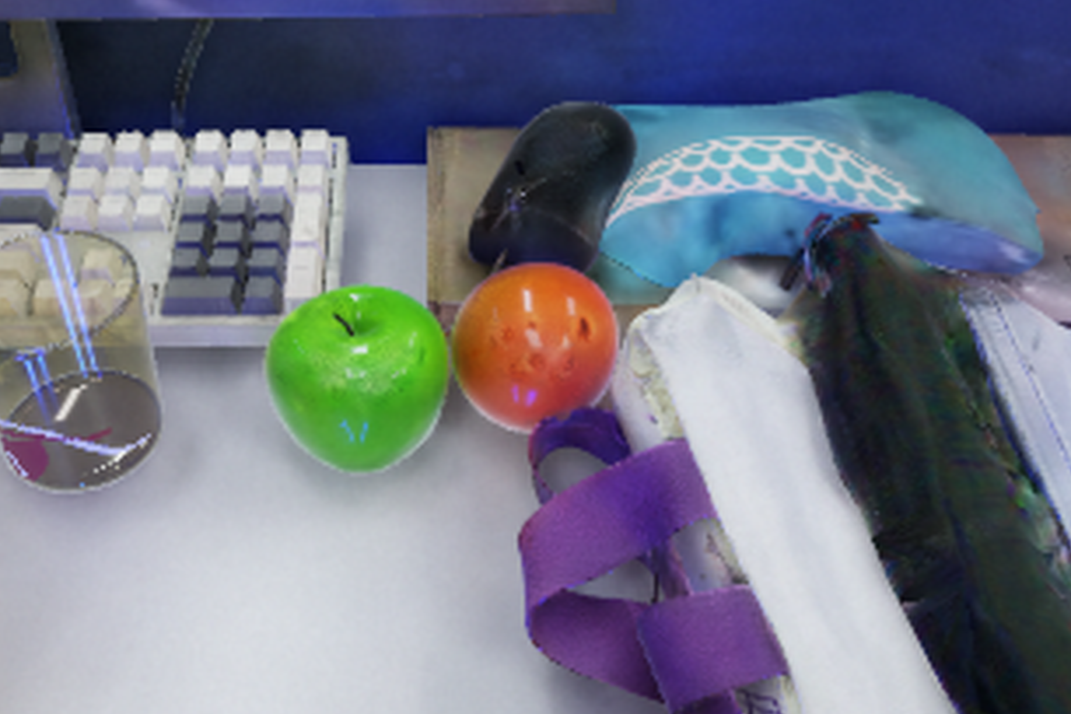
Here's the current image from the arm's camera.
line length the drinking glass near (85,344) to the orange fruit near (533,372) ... 7.1 inches.
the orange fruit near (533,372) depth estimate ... 17.7 inches.
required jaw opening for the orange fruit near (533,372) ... 2.9 inches.
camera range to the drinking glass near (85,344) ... 16.6 inches.
